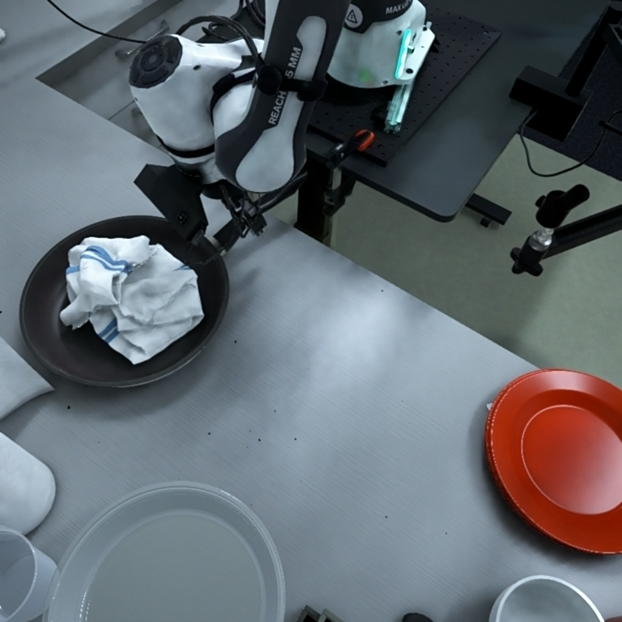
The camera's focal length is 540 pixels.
what is the distance from camera to the spot at (531, 439) minus the distance to the spot at (22, 495)
[inches] Leave out the unit.
=> 5.6
Work out how far the red plate at (487, 448) is from the camera's viewpoint. [inches] Leave out the unit.
=> 29.9
Give me the range from the camera to the spot at (294, 477). [inches] Leave out the unit.
=> 29.7
Am I right that the spot at (307, 223) is closer to the camera than the spot at (306, 432), or not? Yes or no?
=> no
